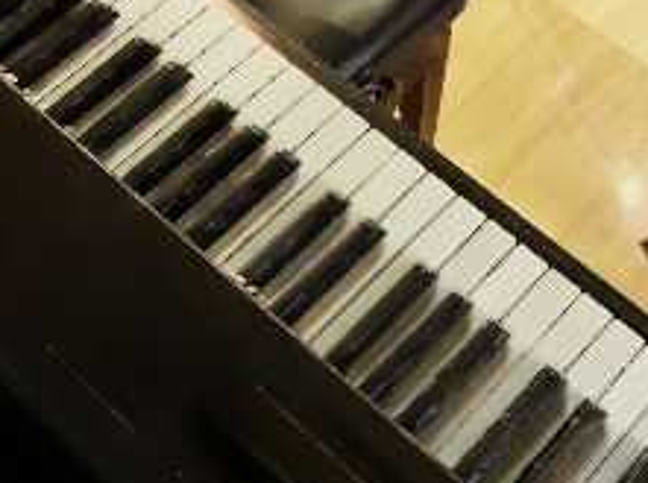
<question>Do you think the white key @ (476, 253) or the spot at (10, 188) is closer to the camera?
A. the white key @ (476, 253) B. the spot at (10, 188)</question>
<answer>B. the spot at (10, 188)</answer>
<question>Next: the spot at (344, 71) or the spot at (180, 4), which is closer to the camera?
A. the spot at (180, 4) B. the spot at (344, 71)</question>
<answer>A. the spot at (180, 4)</answer>
<question>Find the real distance, not the image one, between the white key @ (476, 253) and the spot at (180, 4).
A. 261 mm B. 570 mm C. 119 mm</question>
<answer>A. 261 mm</answer>
